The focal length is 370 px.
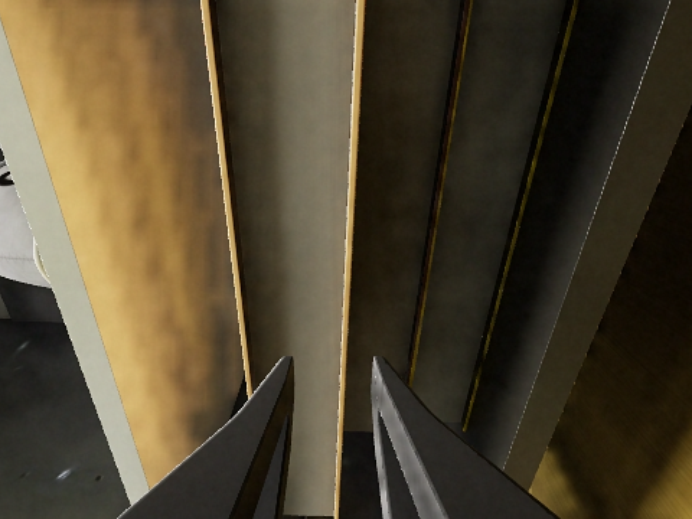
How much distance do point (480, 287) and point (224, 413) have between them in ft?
0.912

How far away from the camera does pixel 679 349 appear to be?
8.89 inches

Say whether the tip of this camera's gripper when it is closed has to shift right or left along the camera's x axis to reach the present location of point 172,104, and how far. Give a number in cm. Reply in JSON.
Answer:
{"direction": "left", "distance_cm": 10.0}

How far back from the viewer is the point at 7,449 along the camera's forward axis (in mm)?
330

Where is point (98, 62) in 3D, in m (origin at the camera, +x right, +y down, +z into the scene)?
(-0.103, -0.082, 0.154)

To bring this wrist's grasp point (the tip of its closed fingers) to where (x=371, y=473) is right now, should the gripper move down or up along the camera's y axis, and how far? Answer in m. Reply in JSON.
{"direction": "down", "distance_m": 0.154}

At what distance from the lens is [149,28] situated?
0.631 ft

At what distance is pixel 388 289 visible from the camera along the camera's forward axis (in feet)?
0.613

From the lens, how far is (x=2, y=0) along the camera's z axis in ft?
0.359

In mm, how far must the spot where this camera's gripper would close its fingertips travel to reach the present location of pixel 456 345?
113

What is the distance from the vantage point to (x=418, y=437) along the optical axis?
67 mm

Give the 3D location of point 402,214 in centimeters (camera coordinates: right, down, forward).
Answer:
(2.6, -2.1, 16.9)

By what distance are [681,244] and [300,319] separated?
0.794 feet

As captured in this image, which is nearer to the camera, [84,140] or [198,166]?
[84,140]

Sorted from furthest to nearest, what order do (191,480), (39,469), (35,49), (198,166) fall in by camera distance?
(39,469) > (198,166) > (35,49) > (191,480)

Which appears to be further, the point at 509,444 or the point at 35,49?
the point at 509,444

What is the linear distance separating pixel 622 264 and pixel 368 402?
0.151 m

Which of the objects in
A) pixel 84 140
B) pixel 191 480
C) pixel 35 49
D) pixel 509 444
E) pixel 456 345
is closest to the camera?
pixel 191 480

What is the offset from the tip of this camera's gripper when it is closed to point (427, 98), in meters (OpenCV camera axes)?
(0.036, -0.097, 0.036)

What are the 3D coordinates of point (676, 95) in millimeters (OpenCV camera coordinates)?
(92, -46, 104)

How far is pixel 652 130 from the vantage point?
4.26 inches

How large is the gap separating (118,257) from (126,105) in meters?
0.072

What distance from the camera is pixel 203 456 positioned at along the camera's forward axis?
0.198 feet

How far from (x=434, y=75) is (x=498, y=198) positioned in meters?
0.060

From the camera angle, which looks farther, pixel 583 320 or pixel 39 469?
pixel 39 469

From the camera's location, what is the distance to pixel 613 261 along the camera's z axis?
0.127m

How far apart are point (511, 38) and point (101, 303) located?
7.80 inches
